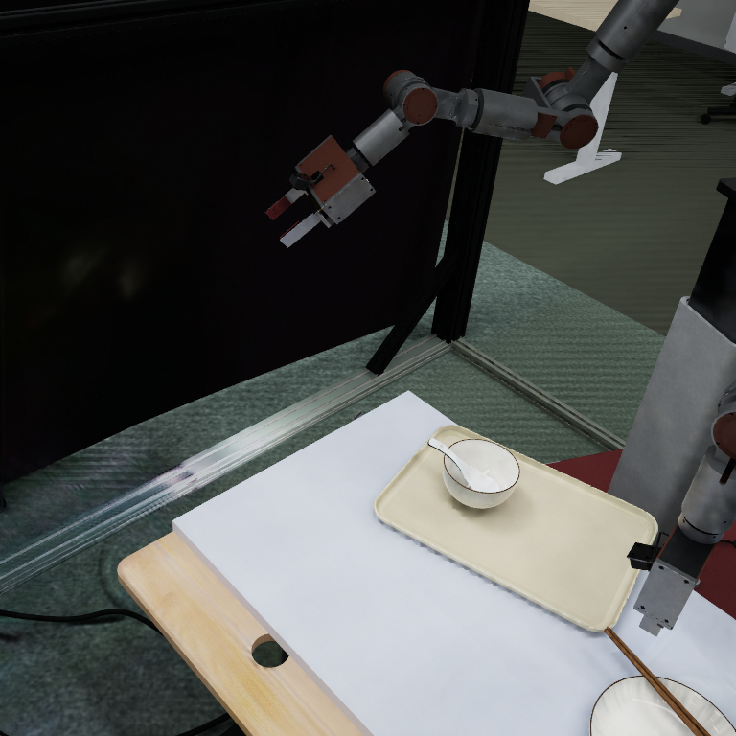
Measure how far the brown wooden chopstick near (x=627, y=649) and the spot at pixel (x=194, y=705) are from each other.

Approx. 0.93 m.

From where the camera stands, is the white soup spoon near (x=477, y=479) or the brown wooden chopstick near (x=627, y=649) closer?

The brown wooden chopstick.

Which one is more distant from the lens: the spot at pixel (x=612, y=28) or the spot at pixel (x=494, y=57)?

The spot at pixel (x=494, y=57).

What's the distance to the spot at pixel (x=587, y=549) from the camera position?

Approx. 1.21 m.

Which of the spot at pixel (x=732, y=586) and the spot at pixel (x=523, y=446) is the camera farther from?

The spot at pixel (x=523, y=446).

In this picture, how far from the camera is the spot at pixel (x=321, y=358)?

Approx. 2.57 m.

